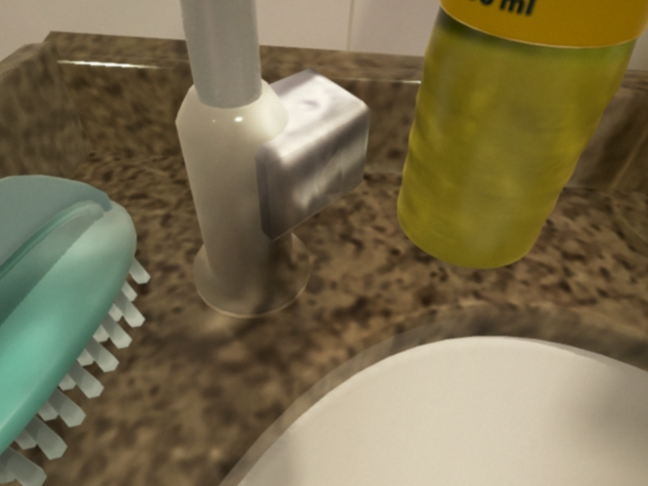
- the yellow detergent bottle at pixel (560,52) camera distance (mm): 119
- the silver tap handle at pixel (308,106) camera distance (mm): 142
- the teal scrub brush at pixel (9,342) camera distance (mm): 124
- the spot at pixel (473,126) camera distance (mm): 141
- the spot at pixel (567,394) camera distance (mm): 205
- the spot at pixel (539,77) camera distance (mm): 124
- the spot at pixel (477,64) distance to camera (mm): 129
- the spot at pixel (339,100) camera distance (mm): 145
